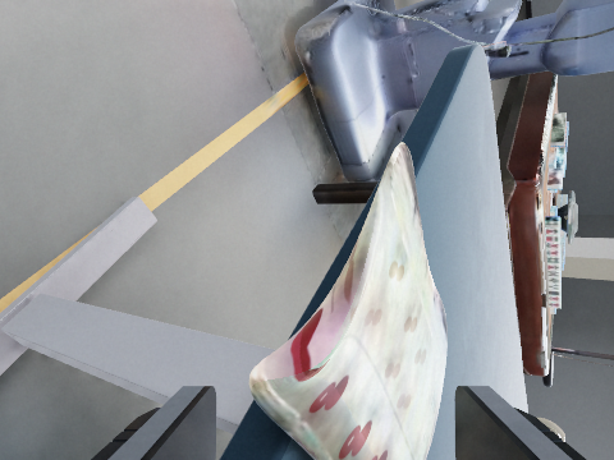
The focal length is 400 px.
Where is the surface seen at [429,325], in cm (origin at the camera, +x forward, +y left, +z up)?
(22.1, -7.0, -5.4)

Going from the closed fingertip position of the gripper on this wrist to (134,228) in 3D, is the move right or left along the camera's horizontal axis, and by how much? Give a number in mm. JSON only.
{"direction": "left", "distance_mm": 377}

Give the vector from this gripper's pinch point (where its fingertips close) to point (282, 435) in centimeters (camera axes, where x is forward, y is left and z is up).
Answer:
(6.0, 1.6, -3.2)

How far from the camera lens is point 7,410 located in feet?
2.38

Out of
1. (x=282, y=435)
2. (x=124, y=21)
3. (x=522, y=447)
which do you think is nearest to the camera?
(x=522, y=447)

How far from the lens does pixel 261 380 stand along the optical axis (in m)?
0.12

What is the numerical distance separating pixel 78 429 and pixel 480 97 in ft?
3.07

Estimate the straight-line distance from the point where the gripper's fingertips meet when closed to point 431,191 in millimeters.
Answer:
221

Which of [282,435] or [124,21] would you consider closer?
[282,435]

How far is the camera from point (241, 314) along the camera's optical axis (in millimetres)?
1184

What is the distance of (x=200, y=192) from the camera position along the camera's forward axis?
105.2cm

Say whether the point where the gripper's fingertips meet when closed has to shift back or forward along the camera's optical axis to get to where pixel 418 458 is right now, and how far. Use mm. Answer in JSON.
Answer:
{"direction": "forward", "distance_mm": 120}

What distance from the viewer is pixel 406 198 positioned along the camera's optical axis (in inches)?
7.32

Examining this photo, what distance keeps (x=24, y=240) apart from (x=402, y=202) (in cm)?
78.4

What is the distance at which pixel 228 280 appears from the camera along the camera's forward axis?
1140mm

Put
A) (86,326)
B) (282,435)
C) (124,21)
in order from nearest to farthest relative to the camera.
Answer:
1. (282,435)
2. (86,326)
3. (124,21)

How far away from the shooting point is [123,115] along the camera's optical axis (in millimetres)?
881

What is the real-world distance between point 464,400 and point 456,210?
27.4 centimetres

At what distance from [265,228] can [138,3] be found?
66.3 centimetres

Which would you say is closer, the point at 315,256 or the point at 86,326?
the point at 86,326

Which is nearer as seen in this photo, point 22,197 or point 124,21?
point 22,197

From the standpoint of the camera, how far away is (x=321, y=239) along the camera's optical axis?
1527 millimetres

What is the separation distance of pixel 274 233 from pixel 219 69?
0.51m

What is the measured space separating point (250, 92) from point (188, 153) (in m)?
0.31

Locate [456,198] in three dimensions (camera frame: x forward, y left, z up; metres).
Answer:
(0.337, -0.130, 0.027)

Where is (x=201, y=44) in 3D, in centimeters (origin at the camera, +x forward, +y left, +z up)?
(104.5, 27.2, 48.4)

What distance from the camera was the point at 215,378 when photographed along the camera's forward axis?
0.42 metres
